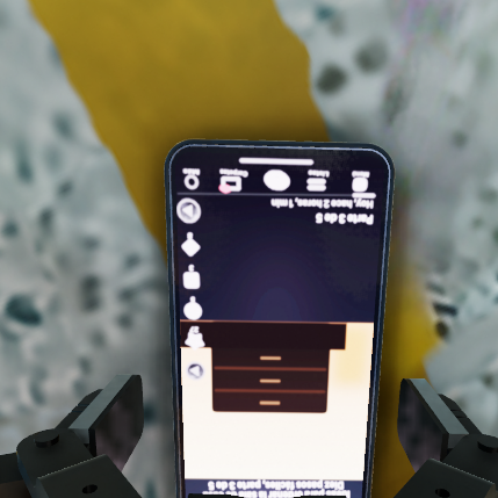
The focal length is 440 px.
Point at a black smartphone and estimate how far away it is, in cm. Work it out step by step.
Position in the image: (246, 259)
Edge pixels: (169, 321), (384, 328)
Apparent span = sqrt((384 - 169)^2 + (328 - 321)^2) = 215 px
True span ≈ 7.6 cm
Depth = focal length * true span / apparent span = 440 * 7.6 / 215 = 15.6 cm
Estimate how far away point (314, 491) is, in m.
0.170
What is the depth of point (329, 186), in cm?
14.5
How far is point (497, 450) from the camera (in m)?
0.099
